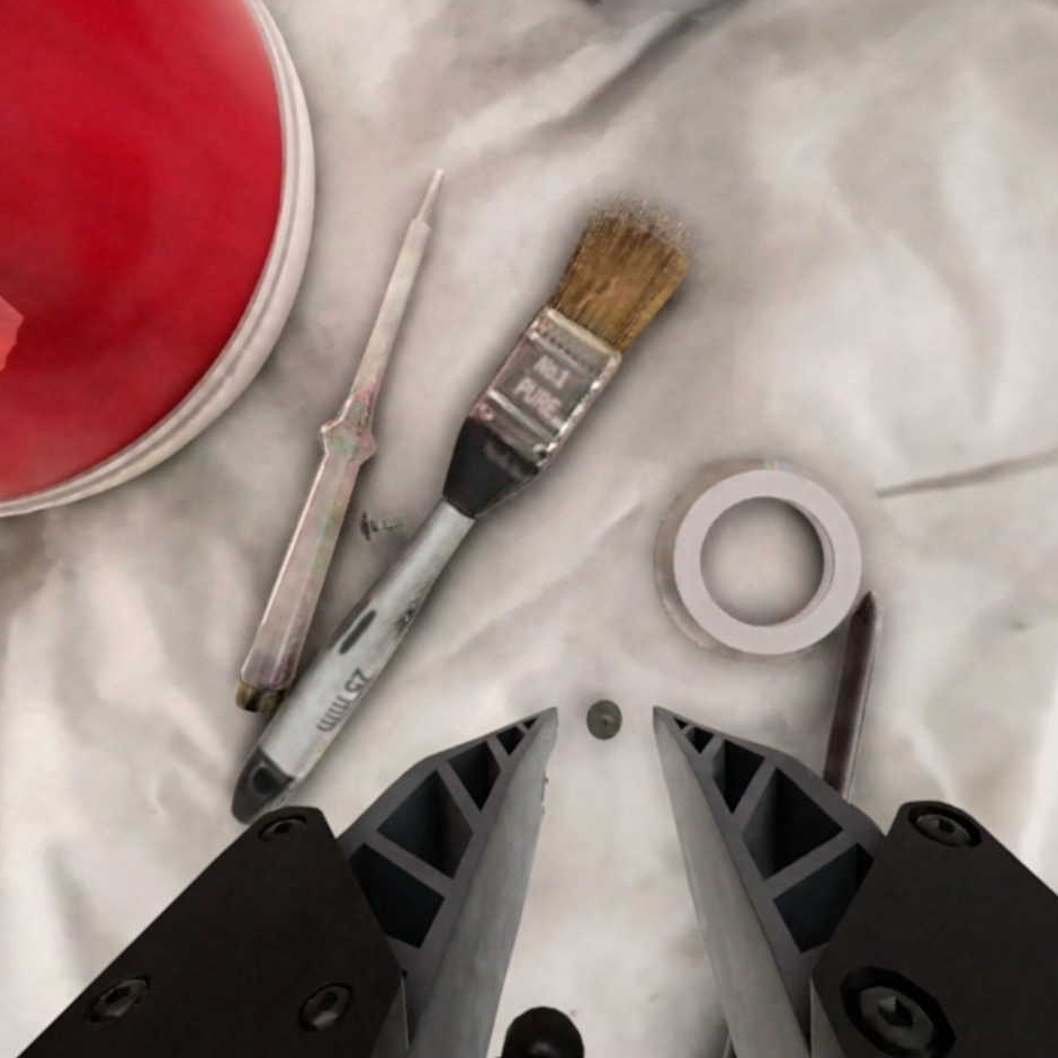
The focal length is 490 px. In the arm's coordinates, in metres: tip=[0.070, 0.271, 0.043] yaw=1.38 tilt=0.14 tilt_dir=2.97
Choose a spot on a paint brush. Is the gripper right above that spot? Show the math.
Paint brush: pixel (589, 321)
Going straight down, the gripper lands at: (605, 706)
Offset right in the picture ≈ -0.002 m
Offset up in the picture ≈ 0.093 m
Picture right, in the arm's axes = (cos(yaw), sin(yaw)) = (cos(1.38), sin(1.38)) = (0.190, 0.982)
Picture up, in the arm's axes = (-sin(yaw), cos(yaw)) = (-0.982, 0.190)
Move = offset right × picture right + offset up × picture up = -0.002 × (0.190, 0.982) + 0.093 × (-0.982, 0.190) = (-0.092, 0.016) m
New position = tip + move = (0.070, 0.271) + (-0.092, 0.016) = (-0.022, 0.287) m
Length of the move = √((-0.092)² + 0.016²) = 0.093 m
Lined up (within 0.02 m)? 0.093 ≥ 0.02, so no
